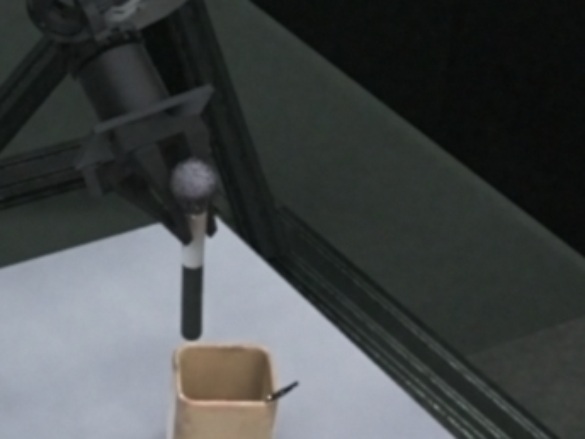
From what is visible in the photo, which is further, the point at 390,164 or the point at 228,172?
the point at 390,164

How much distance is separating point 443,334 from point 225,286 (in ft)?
3.86

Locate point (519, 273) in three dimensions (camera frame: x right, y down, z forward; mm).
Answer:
(303, 72, 3809)

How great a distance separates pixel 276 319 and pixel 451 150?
154.3 centimetres

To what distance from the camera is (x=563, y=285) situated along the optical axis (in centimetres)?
379.5

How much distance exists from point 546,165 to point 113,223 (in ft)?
1.93

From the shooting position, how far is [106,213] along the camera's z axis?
3834 millimetres

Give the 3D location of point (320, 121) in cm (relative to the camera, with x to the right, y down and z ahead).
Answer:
(4.0, -14.0, 408.0)

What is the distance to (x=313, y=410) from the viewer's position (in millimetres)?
2394

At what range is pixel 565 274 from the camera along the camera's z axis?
3816 mm

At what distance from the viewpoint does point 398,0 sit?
4.01 metres

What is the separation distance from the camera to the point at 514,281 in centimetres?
379.1

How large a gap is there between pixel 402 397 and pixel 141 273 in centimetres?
27.5

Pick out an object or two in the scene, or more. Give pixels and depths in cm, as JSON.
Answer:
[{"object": "black makeup brush", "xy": [199, 182], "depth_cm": 210.3}, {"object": "beige square cup", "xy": [220, 407], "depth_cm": 221.1}]

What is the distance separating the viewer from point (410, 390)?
11.710ft

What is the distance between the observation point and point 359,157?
4.01 m
